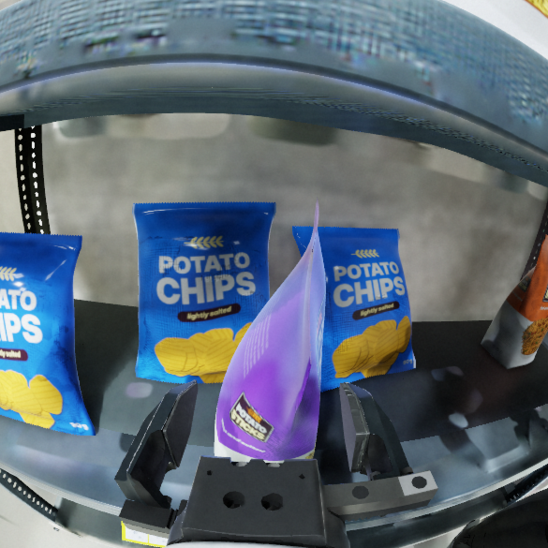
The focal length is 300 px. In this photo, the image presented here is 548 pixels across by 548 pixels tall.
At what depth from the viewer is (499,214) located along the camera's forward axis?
502 mm

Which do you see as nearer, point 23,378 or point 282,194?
point 23,378

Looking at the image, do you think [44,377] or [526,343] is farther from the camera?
[526,343]

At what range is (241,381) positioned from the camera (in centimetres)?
19.1

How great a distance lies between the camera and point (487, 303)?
61.1 centimetres

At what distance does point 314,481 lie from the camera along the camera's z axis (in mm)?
68

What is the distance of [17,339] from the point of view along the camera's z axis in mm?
240

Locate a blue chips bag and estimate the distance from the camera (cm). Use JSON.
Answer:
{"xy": [210, 246], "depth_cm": 36.5}

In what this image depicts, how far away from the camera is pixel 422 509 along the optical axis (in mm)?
234

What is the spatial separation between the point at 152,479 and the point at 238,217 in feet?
1.11

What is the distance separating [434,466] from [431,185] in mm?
457

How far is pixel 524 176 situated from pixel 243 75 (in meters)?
0.57

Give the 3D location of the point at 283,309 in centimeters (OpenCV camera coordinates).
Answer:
(0.6, 2.2, 18.1)

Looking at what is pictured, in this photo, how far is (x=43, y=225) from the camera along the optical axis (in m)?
0.45

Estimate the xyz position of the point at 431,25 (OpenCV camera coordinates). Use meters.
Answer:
(0.041, -0.064, 0.050)

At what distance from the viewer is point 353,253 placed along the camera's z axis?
41.0cm

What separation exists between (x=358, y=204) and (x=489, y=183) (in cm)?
29.4

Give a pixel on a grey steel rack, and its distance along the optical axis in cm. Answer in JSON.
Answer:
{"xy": [27, 156], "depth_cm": 38.7}

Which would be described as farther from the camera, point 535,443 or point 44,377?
point 535,443
